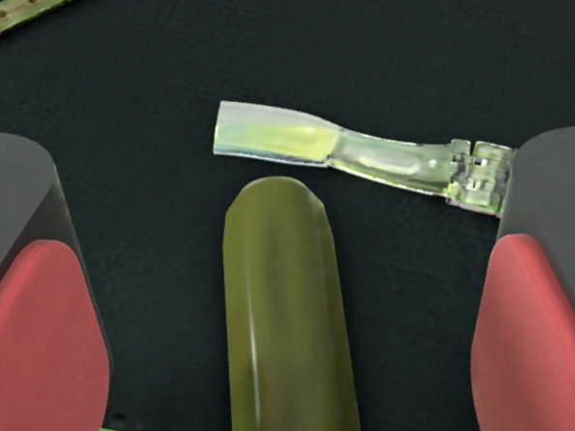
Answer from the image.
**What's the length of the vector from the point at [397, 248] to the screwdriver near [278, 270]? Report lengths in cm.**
3.7 cm

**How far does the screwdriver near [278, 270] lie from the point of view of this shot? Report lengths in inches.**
5.2 in

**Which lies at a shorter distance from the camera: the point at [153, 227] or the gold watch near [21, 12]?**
the point at [153, 227]

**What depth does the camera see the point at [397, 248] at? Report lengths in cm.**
15.7 cm

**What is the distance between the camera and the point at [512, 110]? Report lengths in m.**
0.175 m

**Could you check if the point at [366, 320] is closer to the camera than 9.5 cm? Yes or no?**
no

